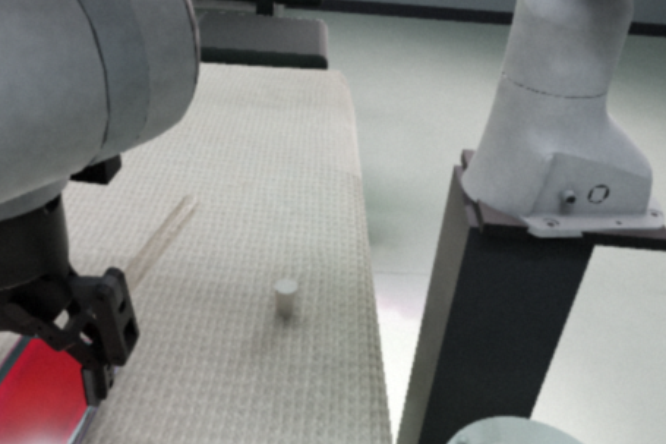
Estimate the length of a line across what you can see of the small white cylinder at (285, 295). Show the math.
True span ≈ 3.2 cm
Opposite edges: (285, 278), (285, 316)
Apparent span = 316 - 278 = 38 px
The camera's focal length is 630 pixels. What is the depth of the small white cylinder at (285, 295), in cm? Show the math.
Distance from the camera = focal length · true span / apparent span = 630 · 3.2 / 38 = 53.1 cm
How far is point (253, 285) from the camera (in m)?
0.575
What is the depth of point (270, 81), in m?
0.991
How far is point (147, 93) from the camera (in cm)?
24.0
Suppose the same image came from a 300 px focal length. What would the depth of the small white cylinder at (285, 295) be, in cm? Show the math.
Distance from the camera = focal length · true span / apparent span = 300 · 3.2 / 38 = 25.3 cm
